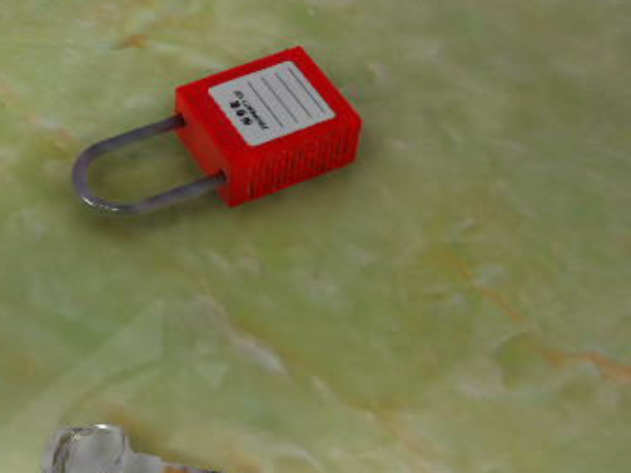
Question: nearer the camera? the grey key at (92, 451) or the red padlock
Answer: the grey key

Question: How much is the width of the red padlock?
Answer: 42 mm

Question: how long is the red padlock actually, not in the image
Answer: 88 mm

